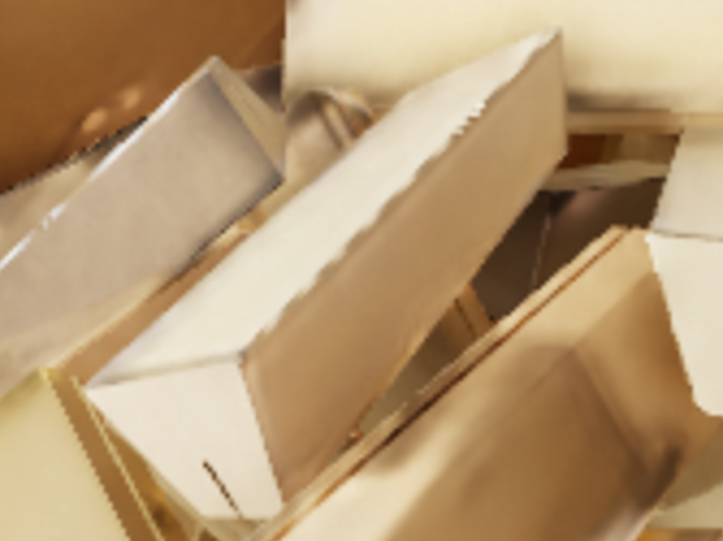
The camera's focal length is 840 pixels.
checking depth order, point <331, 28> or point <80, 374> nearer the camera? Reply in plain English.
point <80, 374>
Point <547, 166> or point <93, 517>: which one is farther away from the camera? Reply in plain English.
It would be point <547, 166>.
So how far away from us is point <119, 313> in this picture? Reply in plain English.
0.141m, roughly.
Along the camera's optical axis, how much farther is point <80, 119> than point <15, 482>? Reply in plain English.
0.064m, approximately.
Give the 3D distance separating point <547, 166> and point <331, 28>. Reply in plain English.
It's about 0.047m.
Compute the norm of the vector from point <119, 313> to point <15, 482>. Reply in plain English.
Just about 0.034m.
